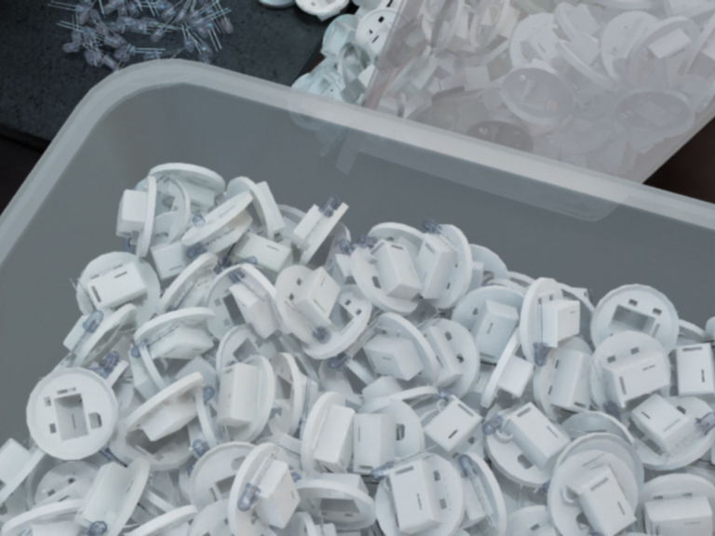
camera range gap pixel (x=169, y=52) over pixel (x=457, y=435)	21.0 centimetres
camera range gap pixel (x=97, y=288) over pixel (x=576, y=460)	5.2 centimetres
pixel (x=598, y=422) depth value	34.4 centimetres
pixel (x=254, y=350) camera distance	37.6 centimetres
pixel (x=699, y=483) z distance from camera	32.7 centimetres
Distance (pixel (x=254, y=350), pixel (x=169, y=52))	24.3 centimetres
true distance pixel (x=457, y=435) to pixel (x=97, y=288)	15.2 centimetres
